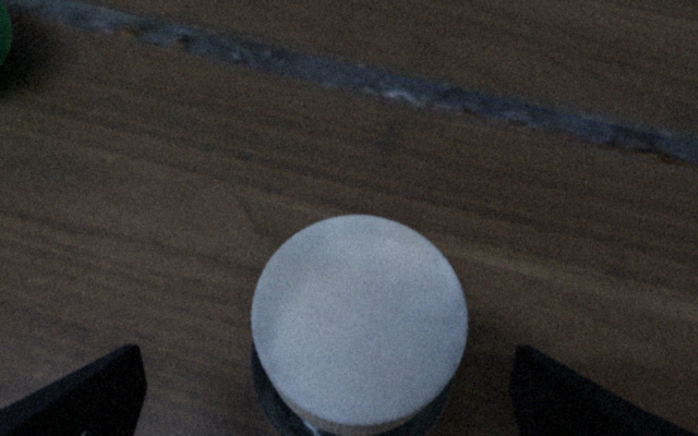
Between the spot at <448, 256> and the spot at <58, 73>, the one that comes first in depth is the spot at <448, 256>.
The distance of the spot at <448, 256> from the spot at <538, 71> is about 0.115 m.
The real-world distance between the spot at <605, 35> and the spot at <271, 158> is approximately 0.188 m.
